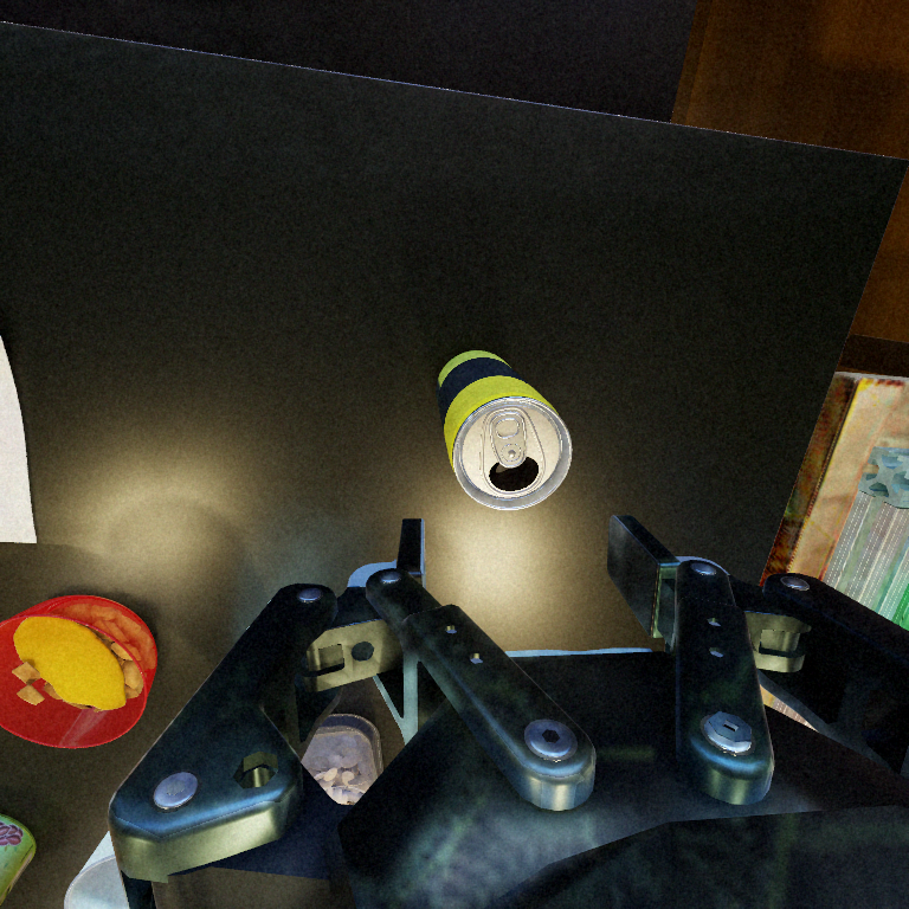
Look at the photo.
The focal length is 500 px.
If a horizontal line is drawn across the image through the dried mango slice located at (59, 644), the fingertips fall above it.
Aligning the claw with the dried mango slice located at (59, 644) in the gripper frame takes 30.5 centimetres left and 16.1 centimetres down.
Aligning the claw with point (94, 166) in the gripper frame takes 22.4 centimetres left and 15.8 centimetres up.
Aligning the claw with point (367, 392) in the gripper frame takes 7.2 centimetres left and 2.1 centimetres up.
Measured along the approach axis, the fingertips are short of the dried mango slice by 17.7 centimetres.
